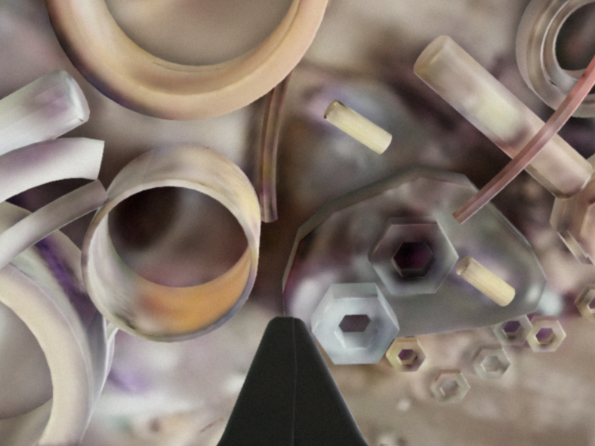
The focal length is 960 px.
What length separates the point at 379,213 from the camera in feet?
0.559

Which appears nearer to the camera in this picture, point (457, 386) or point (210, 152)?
point (210, 152)

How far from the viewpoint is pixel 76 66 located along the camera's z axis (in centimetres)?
14.4

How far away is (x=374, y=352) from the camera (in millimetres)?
174

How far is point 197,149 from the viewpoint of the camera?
0.170 metres

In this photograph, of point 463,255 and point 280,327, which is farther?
point 463,255

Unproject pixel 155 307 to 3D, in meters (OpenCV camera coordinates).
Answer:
(-0.026, 0.015, 0.173)

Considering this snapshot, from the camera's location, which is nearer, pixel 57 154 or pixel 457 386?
pixel 57 154

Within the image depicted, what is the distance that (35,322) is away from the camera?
0.159m

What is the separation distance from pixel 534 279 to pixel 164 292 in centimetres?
6.8

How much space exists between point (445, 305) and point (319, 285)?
0.077 ft

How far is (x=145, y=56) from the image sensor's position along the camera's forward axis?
16.3 centimetres

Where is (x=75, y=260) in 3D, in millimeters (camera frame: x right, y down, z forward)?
(-41, 7, 174)

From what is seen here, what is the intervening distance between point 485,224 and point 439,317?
0.065ft

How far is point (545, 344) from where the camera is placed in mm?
187

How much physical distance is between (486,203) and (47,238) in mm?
78

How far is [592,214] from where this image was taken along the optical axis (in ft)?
0.547

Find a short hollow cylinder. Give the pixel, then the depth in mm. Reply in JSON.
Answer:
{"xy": [100, 273], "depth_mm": 167}
